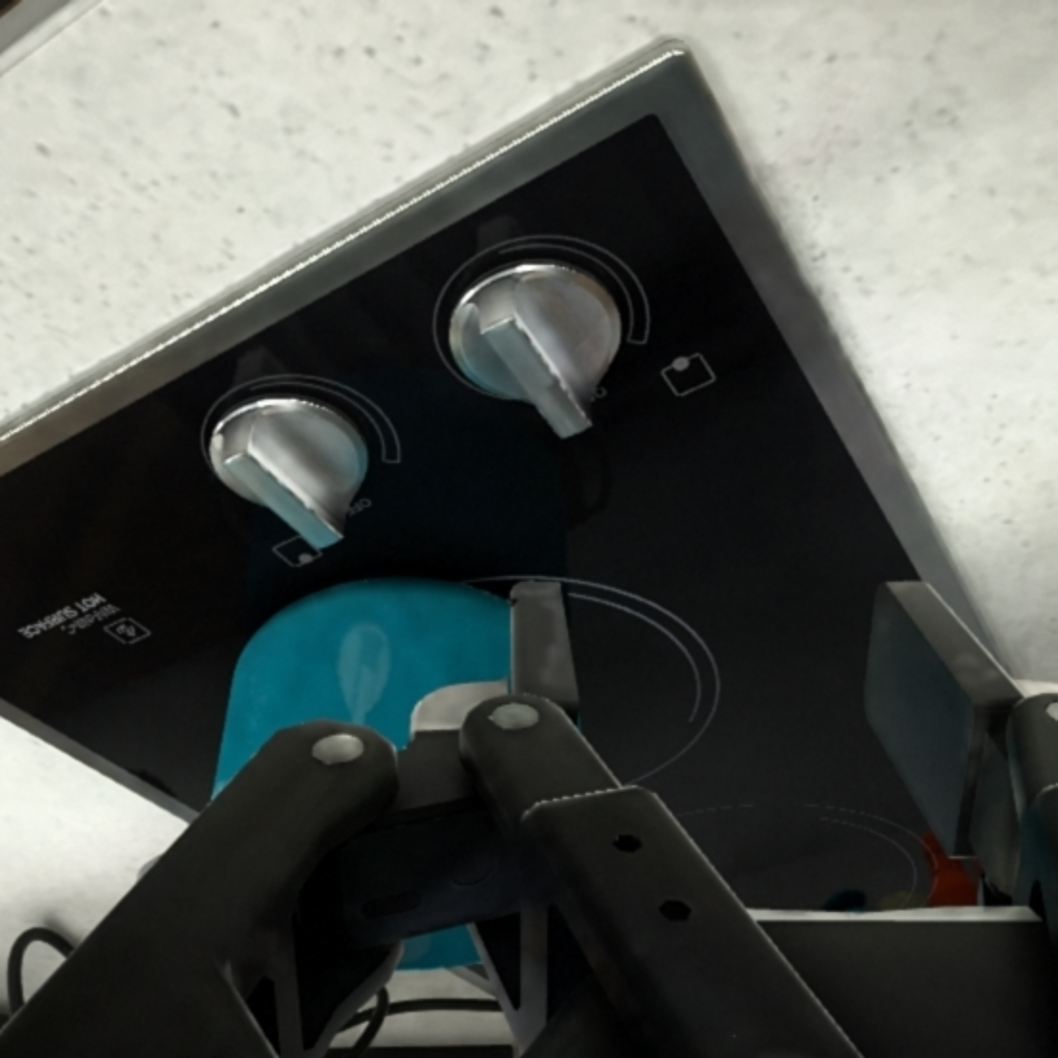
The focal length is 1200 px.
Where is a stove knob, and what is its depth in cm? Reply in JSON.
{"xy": [256, 457], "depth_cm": 29.3}
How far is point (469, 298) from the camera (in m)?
0.275
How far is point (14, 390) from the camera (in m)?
0.306
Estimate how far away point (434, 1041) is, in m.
0.683
